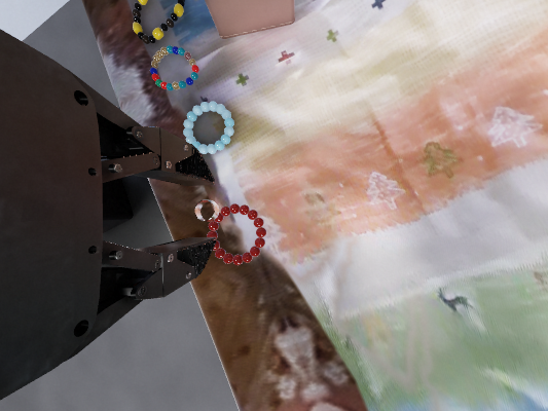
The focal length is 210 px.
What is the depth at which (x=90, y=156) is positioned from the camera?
0.217 feet

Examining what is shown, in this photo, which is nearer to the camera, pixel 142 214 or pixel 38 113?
pixel 38 113

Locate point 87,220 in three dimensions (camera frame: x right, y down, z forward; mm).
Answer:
(-58, 4, 65)

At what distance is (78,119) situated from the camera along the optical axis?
63 millimetres

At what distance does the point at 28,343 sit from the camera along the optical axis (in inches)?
1.97

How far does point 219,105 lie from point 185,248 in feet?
0.68

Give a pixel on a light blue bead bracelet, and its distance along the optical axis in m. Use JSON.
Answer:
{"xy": [197, 110], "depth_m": 0.278}

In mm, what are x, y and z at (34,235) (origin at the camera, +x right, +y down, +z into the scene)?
(-59, 7, 52)

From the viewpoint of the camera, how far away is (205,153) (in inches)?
10.99

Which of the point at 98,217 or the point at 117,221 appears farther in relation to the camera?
the point at 117,221

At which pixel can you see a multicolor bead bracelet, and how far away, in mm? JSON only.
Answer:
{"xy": [176, 85], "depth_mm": 283}

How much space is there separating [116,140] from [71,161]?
5.0 centimetres

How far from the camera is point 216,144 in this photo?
0.27 metres

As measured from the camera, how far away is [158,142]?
118 millimetres

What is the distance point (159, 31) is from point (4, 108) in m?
0.34

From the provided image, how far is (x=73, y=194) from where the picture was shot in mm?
61

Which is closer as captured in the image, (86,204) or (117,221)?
(86,204)

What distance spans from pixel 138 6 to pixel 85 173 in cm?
38.6

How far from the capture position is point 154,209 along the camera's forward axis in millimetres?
638

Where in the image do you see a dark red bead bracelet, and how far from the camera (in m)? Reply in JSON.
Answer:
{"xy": [214, 227], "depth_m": 0.266}
